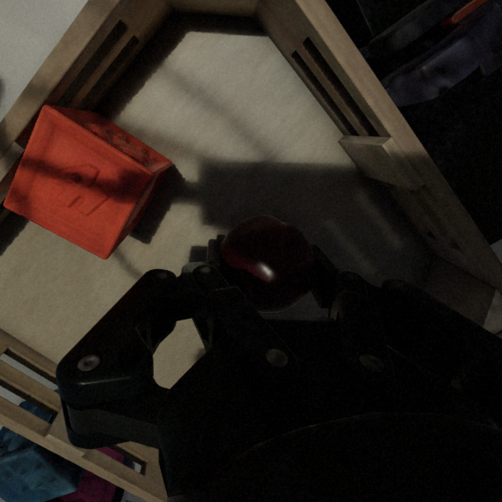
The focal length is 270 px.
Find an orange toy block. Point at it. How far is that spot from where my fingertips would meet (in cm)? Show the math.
Where the fingertips would meet: at (260, 254), depth ~ 17.1 cm
Orange toy block: at (72, 163), depth ~ 12.3 cm
Forward = object depth - fingertip depth = 12.3 - 17.1 = -4.8 cm
Right of the fingertips ~ -9.3 cm
Down from the fingertips ~ -4.6 cm
Distance = sqrt(forward**2 + right**2 + down**2) = sqrt((-4.8)**2 + (-9.3)**2 + (-4.6)**2) = 11.4 cm
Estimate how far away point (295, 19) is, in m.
0.115
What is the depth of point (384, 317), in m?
0.117
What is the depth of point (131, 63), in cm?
15.3
